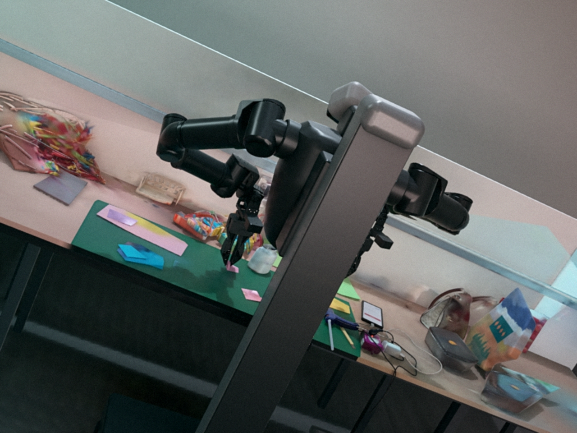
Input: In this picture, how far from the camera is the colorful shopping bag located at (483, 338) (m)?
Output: 2.72 m.
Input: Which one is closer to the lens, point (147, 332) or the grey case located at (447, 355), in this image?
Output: The grey case located at (447, 355).
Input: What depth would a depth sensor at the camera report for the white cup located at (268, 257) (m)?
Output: 2.57 m.
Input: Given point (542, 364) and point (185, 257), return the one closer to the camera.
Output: Point (185, 257).
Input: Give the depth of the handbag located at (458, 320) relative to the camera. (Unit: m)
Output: 2.83 m.
